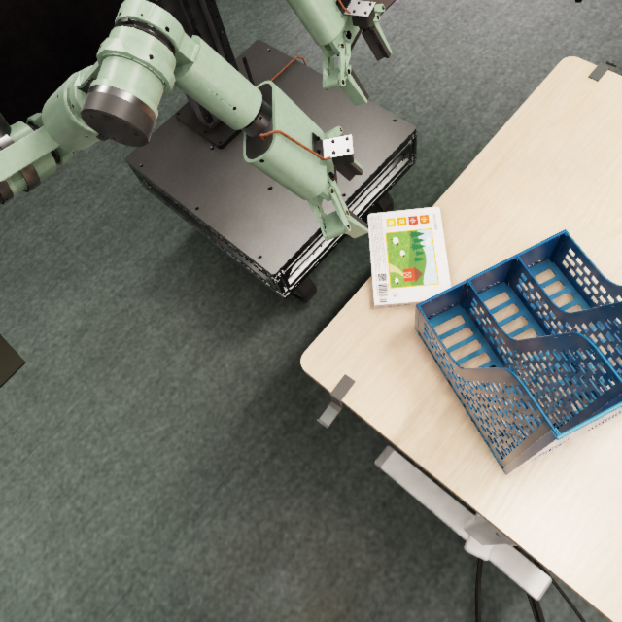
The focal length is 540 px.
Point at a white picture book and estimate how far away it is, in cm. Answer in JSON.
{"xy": [397, 279], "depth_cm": 89.5}
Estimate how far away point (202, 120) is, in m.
1.398
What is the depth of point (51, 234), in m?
1.889
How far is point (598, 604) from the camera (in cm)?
68.7
